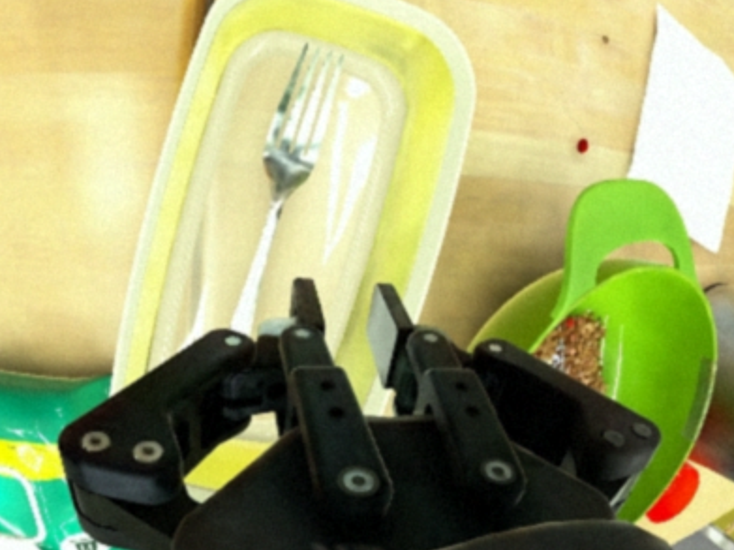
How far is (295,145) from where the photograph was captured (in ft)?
0.755

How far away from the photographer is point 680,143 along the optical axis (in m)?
0.309

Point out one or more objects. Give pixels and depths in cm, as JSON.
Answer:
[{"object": "steel fork", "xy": [280, 169], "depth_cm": 23.0}, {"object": "white napkin", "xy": [697, 156], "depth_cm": 31.8}, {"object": "green bowl", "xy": [678, 361], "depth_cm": 26.8}]

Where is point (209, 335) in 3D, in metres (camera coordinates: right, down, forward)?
(-0.039, 0.016, 0.114)

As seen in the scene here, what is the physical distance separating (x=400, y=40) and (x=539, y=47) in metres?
0.119

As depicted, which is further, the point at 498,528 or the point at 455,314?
the point at 455,314

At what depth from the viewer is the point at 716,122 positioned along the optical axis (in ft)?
1.052

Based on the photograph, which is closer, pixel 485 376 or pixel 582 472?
pixel 582 472

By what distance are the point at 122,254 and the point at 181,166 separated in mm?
70

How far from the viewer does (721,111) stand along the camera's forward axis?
1.054 ft

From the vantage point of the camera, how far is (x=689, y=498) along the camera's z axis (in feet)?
1.159

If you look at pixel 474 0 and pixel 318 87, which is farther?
pixel 474 0

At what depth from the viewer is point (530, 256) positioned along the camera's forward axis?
0.942ft

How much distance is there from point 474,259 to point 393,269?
0.075 metres

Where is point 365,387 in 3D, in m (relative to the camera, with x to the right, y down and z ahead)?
(0.000, 0.052, 0.218)

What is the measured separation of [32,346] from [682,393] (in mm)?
402

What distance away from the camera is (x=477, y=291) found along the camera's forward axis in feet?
0.923

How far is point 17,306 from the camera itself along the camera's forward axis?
0.694ft
